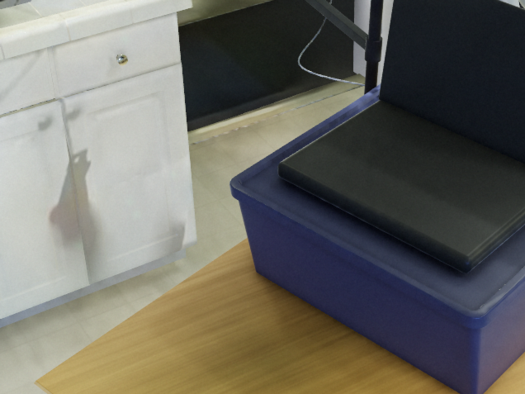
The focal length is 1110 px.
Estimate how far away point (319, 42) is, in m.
4.475
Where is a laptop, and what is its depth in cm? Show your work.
Position in the image: (446, 173)
Opposite edges: (391, 235), (511, 4)
Apparent span = √((511 - 391)² + (235 - 4)²) = 260 px
Real span ≈ 41.5 cm
Depth = focal length · real span / apparent span = 1110 · 41.5 / 260 = 177.2 cm
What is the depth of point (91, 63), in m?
2.745
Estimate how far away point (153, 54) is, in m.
2.830
